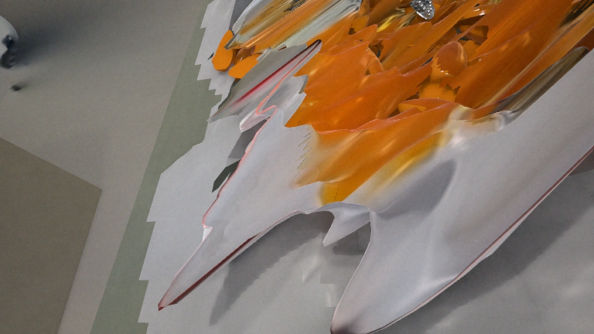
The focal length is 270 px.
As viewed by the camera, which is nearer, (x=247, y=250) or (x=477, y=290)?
(x=477, y=290)

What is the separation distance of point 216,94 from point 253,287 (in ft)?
1.129

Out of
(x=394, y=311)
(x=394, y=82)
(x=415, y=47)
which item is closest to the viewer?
(x=394, y=311)

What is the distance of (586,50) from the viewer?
219 millimetres

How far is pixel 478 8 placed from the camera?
36.7 cm

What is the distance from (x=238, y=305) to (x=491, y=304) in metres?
0.194

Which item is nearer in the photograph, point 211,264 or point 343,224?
point 343,224

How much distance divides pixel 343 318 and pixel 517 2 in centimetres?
40.9

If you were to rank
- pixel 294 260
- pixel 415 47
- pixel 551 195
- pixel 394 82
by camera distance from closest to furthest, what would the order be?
pixel 551 195, pixel 294 260, pixel 394 82, pixel 415 47

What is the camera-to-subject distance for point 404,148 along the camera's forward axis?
24.8 centimetres

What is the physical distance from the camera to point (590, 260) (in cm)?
14.2

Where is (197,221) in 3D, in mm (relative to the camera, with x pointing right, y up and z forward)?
(-118, -65, 326)

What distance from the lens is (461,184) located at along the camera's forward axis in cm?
18.6

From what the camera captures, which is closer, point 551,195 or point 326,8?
point 551,195

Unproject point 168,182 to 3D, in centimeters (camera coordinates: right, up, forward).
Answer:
(-18.6, -2.2, 39.9)

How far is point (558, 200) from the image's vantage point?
171mm

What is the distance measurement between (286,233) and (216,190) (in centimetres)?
10.7

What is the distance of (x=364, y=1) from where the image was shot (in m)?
0.413

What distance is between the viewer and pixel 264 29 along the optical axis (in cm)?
48.1

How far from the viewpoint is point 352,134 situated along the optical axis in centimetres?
27.6

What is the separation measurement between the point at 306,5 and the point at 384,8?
0.399 feet

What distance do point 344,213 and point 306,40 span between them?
0.290 meters

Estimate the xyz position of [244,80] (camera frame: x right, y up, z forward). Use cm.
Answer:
(-6.1, 9.9, 31.4)
